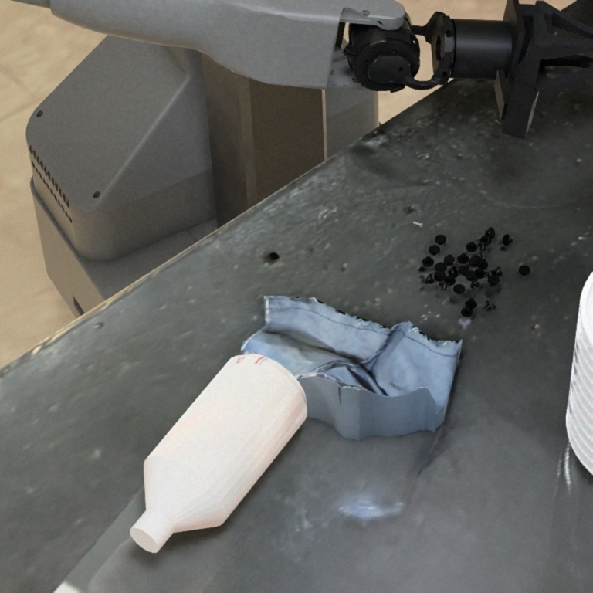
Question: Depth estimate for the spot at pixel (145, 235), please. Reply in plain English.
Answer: Roughly 3.04 metres from the viewpoint.

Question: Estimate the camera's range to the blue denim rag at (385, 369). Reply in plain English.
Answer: 2.00 metres from the camera.

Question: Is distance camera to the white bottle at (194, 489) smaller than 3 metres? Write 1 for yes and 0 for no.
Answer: 1

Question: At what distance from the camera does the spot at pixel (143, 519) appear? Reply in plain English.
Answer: Roughly 1.85 metres from the viewpoint.

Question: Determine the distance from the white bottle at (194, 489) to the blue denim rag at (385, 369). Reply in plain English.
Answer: It's about 0.25 metres.

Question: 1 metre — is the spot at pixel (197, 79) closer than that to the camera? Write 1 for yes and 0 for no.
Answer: 0

